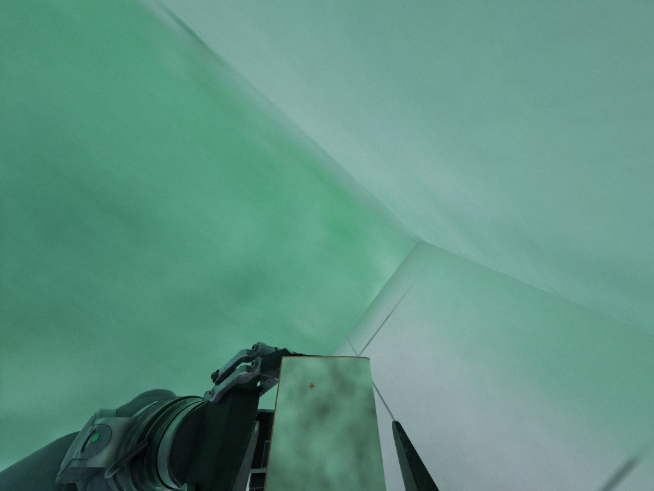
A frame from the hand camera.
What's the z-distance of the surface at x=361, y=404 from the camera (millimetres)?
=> 108 mm
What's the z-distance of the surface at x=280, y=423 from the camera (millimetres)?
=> 102 mm
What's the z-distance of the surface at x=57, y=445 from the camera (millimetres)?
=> 248 mm
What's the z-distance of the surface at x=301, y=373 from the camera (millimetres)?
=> 117 mm
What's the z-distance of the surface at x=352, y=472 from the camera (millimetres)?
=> 91 mm
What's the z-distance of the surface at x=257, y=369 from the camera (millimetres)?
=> 153 mm
